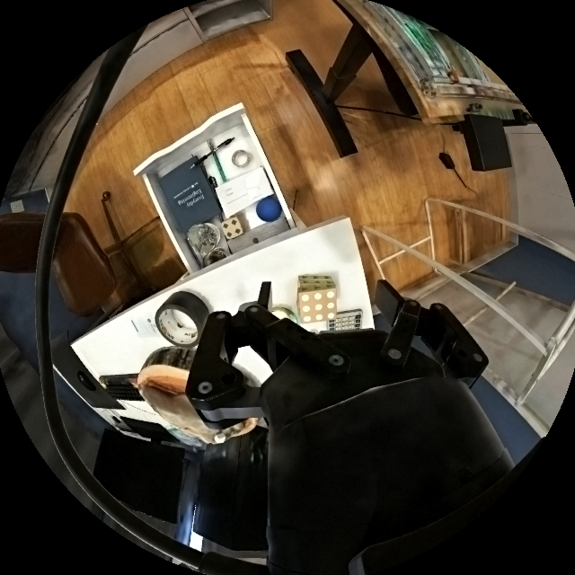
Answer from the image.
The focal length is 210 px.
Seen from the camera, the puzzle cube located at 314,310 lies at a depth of 12.1 inches.
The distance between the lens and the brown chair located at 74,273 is 23.6 inches.
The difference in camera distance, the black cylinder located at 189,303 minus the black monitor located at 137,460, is -5.9 inches.
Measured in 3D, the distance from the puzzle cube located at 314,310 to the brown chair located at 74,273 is 43.3 inches.
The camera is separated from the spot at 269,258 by 12.9 inches.
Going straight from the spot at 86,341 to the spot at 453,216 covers 76.6 inches.
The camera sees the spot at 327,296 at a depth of 11.7 inches.
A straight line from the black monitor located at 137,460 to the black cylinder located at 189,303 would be 33.7 inches long.
